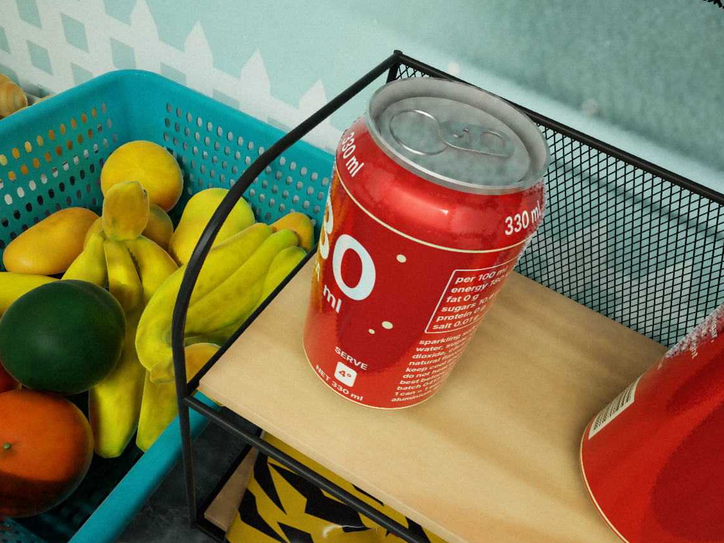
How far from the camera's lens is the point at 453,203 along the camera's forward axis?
0.447ft

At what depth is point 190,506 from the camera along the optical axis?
0.969 feet

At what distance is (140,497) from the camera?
0.767 feet

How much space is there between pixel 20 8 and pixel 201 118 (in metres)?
0.254

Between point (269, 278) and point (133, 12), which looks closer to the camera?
point (269, 278)

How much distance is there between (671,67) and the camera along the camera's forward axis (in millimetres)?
299

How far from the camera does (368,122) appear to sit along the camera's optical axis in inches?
5.67

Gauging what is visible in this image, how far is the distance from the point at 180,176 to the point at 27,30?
26.0cm

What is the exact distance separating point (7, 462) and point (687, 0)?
42.9 cm

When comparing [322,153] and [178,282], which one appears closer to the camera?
[178,282]

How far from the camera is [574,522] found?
0.200 metres

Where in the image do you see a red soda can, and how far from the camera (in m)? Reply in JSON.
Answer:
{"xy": [421, 224], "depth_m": 0.138}

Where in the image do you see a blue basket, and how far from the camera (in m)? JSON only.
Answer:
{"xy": [144, 98], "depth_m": 0.468}

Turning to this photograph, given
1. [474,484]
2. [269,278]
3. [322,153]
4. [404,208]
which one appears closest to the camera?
[404,208]

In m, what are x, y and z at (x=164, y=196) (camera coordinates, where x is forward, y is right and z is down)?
(0.451, -0.169, -0.064)

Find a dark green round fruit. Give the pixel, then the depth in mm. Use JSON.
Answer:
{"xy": [76, 317], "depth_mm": 300}

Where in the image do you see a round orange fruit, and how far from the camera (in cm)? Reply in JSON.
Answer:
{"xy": [21, 472], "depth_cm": 27.0}

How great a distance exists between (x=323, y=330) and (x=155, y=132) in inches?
14.61

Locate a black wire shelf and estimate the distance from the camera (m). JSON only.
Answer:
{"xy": [477, 489], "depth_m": 0.201}

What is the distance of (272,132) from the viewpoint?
43.9cm

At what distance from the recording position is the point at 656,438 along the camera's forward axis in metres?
0.168

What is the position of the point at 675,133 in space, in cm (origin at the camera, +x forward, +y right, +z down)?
(31.7, 18.9, -8.3)
